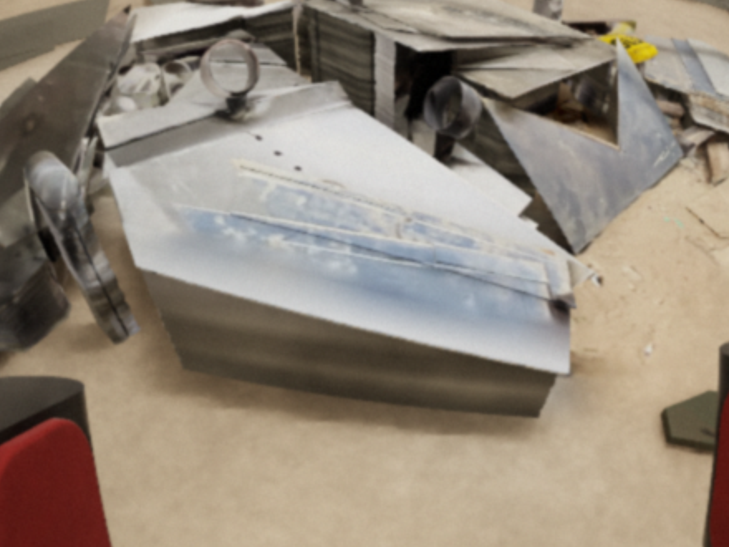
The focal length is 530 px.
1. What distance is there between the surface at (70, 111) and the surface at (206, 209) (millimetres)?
236 mm
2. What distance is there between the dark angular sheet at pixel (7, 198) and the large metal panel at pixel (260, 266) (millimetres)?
255 mm
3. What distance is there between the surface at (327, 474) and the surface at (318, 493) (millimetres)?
15 mm
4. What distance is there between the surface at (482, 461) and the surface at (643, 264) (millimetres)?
280 mm
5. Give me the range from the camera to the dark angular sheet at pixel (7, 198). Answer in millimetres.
388 mm
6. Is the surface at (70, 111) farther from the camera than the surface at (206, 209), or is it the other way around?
The surface at (70, 111)
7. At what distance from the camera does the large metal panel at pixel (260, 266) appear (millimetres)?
350 mm
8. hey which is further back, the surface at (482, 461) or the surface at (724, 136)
The surface at (724, 136)
